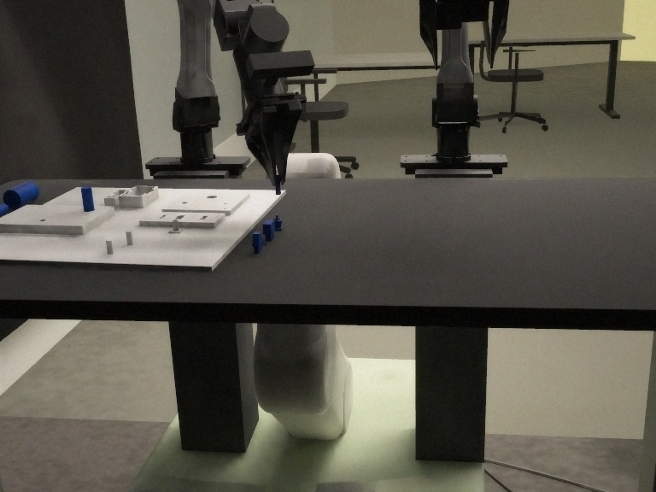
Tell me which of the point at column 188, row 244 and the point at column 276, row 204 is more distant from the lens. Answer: The point at column 276, row 204
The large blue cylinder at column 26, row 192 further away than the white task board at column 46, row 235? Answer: Yes
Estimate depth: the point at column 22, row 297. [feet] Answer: 3.1 feet
